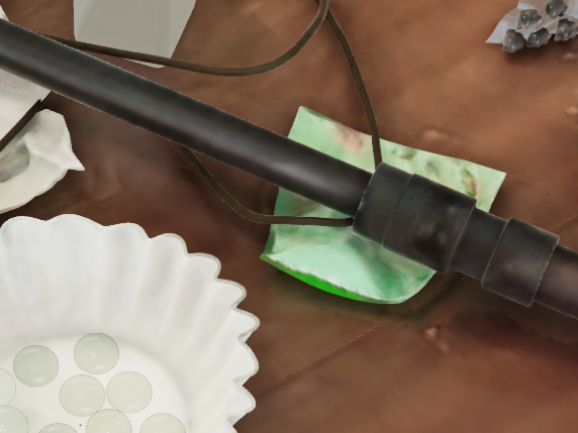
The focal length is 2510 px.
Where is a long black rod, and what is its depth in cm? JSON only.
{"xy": [434, 234], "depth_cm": 96.1}
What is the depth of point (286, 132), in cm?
104.5
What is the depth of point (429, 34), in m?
1.08
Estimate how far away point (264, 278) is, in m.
1.00
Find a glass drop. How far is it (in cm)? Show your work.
Position in the image: (79, 395)
Edge pixels: (58, 395), (104, 395)
Size in the image = 104 - 58 = 46 px
True size ~ 1.8 cm
Distance = focal length * true size / size in the image = 2510 * 1.8 / 46 = 98.2 cm
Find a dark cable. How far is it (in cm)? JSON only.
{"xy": [320, 16], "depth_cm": 100.9}
